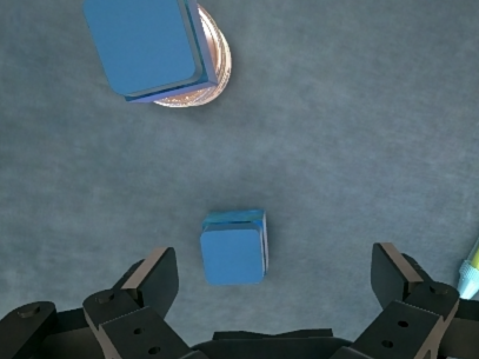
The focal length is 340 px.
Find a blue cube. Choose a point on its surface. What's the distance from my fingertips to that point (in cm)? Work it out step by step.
Where the fingertips would meet: at (274, 259), depth ≈ 15.4 cm
Blue cube: at (172, 58), depth ≈ 21.6 cm
Forward = object depth − fingertip depth = 21.6 − 15.4 = 6.2 cm
Right of the fingertips ≈ -6.7 cm
Down from the fingertips ≈ -12.1 cm
Straight-line distance = √(forward² + right² + down²) = √(6.2² + (-6.7)² + (-12.1)²) = 15.2 cm
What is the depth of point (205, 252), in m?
0.33
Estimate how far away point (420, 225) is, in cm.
38.3
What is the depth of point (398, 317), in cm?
8.2
